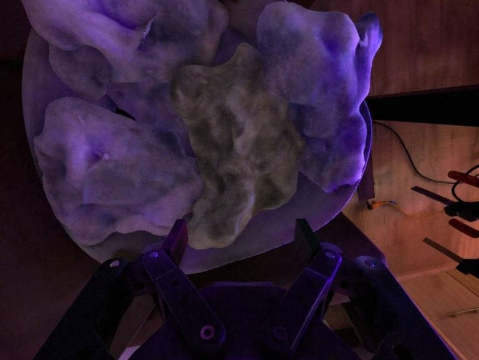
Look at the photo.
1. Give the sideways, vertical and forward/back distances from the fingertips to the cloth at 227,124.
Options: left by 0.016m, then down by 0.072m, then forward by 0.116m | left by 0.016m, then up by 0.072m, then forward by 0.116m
left by 0.016m, then up by 0.072m, then forward by 0.116m
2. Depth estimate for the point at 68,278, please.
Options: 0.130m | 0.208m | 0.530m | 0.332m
0.332m
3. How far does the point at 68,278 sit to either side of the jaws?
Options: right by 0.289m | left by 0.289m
left by 0.289m
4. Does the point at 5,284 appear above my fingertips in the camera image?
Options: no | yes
no
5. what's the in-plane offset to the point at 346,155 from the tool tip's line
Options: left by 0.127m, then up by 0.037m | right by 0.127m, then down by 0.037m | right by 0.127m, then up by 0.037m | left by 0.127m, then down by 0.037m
right by 0.127m, then up by 0.037m
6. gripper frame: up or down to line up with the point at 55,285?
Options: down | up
down
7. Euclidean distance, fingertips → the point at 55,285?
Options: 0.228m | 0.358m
0.358m
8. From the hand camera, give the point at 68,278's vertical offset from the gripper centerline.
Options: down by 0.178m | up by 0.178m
down by 0.178m
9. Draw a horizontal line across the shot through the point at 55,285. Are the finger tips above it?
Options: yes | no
yes
